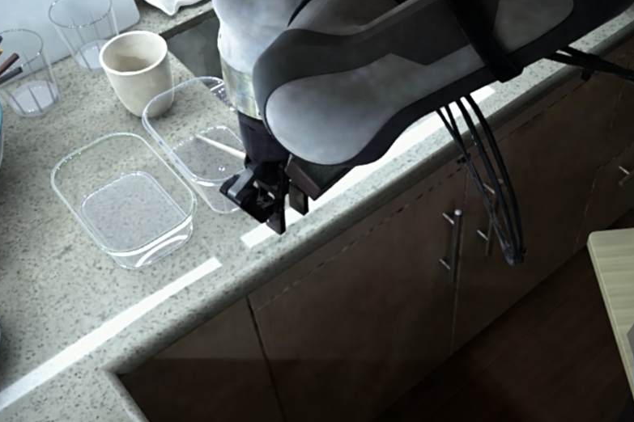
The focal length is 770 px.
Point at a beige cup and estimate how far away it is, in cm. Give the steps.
Location: (130, 73)
Endpoints: (112, 85), (168, 56)
Apparent size = √((168 - 112)² + (85 - 56)²) = 63 px
Actual size ≈ 8.7 cm
Depth = focal length · actual size / apparent size = 770 · 8.7 / 63 = 106.3 cm
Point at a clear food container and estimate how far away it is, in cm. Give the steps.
Location: (140, 201)
Endpoints: (85, 230), (168, 165)
Apparent size = √((168 - 85)² + (230 - 165)²) = 105 px
Actual size ≈ 12.9 cm
Depth = focal length · actual size / apparent size = 770 · 12.9 / 105 = 94.6 cm
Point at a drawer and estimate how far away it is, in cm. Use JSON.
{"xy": [615, 175], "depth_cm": 174.3}
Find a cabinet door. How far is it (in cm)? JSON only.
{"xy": [346, 307], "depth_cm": 122.5}
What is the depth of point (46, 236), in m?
0.987
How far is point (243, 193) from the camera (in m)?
0.681
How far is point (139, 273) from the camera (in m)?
0.951
